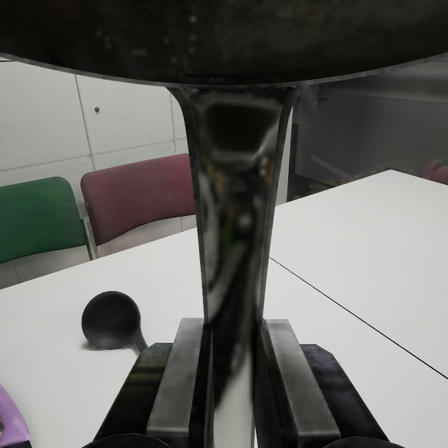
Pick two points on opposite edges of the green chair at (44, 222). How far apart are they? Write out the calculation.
Physical size ≈ 26.6 cm
Edges: (43, 178), (46, 251)
Size in pixels = sqrt((46 - 43)^2 + (251 - 178)^2) = 73 px
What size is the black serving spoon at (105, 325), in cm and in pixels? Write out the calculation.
Physical size ≈ 9.1 cm
Edges: (82, 331), (141, 317)
Size in pixels = sqrt((141 - 82)^2 + (331 - 317)^2) = 61 px
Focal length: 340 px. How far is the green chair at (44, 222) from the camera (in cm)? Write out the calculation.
Depth = focal length * physical size / size in pixels = 340 * 26.6 / 73 = 123.9 cm
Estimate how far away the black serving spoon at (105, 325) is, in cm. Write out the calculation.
Depth = focal length * physical size / size in pixels = 340 * 9.1 / 61 = 50.7 cm
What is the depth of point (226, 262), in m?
0.061
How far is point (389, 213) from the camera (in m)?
0.942
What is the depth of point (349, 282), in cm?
67.4
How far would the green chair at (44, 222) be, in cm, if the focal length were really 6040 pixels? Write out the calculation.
Depth = focal length * physical size / size in pixels = 6040 * 26.6 / 73 = 2200.9 cm
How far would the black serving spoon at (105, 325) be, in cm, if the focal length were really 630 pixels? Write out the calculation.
Depth = focal length * physical size / size in pixels = 630 * 9.1 / 61 = 94.0 cm
